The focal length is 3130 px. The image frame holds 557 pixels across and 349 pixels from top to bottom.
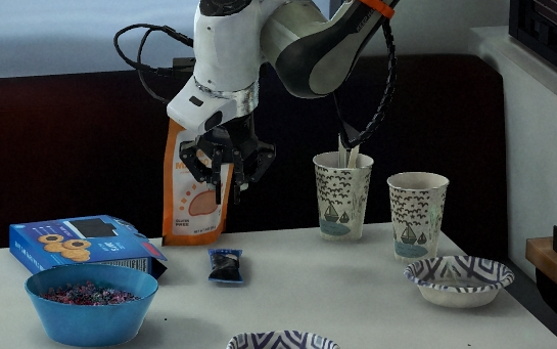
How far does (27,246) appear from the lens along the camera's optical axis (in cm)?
436.6

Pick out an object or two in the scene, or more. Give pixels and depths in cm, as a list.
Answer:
- blue bowl (99,326): 404.6 cm
- patterned paper bowl (456,272): 434.2 cm
- blue snack wrapper (226,262): 437.2 cm
- paper cup (415,222): 440.5 cm

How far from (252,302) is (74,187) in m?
0.846

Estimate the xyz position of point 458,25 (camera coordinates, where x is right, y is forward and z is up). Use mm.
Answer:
(310, 5390, 257)

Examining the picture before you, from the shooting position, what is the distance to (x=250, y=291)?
4304 millimetres

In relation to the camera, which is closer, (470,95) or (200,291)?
(200,291)

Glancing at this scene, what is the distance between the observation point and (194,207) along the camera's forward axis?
447.0 cm

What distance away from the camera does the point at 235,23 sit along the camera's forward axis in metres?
4.116

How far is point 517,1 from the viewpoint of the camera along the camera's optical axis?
529.4cm

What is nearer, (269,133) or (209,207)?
(209,207)

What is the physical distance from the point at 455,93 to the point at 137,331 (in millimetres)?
1252

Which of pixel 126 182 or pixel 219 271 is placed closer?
pixel 219 271

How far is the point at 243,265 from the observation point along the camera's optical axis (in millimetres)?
4411

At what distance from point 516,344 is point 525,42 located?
1.239 m

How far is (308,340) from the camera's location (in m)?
4.026

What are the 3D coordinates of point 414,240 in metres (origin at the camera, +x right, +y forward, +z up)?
(0.192, 4.416, -0.092)

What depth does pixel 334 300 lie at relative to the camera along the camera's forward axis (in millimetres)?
4274

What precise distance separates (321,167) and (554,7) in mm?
840
